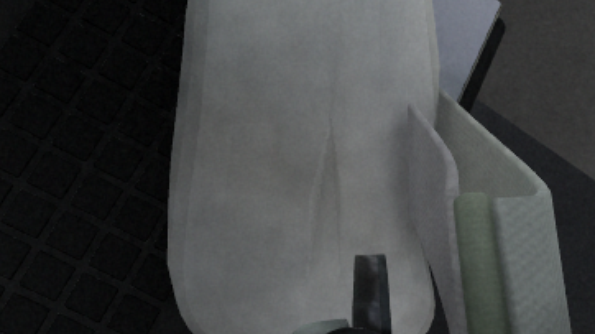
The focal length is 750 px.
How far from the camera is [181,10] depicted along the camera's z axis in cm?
35.2

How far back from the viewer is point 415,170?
0.256 meters

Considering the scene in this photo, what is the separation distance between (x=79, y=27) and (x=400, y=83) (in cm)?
15.1

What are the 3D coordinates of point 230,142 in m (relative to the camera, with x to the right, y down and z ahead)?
(-0.022, -0.008, 0.248)

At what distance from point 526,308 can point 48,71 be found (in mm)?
247

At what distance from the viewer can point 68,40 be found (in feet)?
1.098

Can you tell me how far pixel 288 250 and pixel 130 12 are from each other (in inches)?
6.01

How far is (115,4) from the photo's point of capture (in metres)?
0.345

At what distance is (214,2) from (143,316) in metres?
0.132

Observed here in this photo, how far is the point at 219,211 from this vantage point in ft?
0.813

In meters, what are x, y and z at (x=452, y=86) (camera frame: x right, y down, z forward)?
(0.079, -0.041, 0.376)

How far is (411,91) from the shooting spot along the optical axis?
27.3 centimetres

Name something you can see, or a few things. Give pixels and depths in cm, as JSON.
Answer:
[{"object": "white vr headset", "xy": [304, 181], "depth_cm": 25.4}]

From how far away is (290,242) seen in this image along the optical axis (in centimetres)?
25.4

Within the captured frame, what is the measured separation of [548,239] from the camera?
0.516 ft
